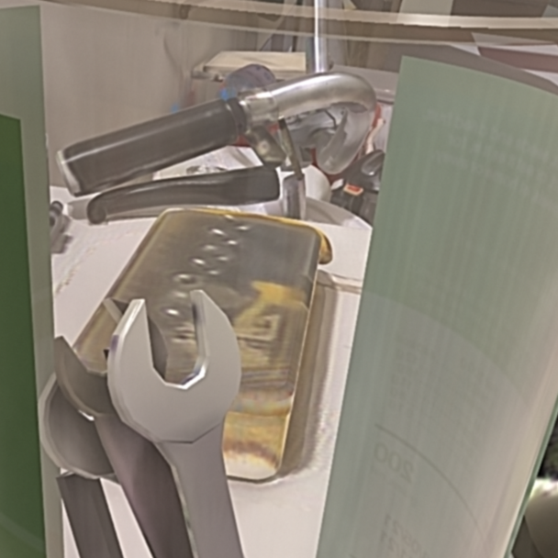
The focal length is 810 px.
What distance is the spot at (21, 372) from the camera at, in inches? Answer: About 3.0 inches.
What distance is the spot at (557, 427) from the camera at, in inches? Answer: About 9.6 inches.
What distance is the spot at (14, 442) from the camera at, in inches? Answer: About 3.2 inches.
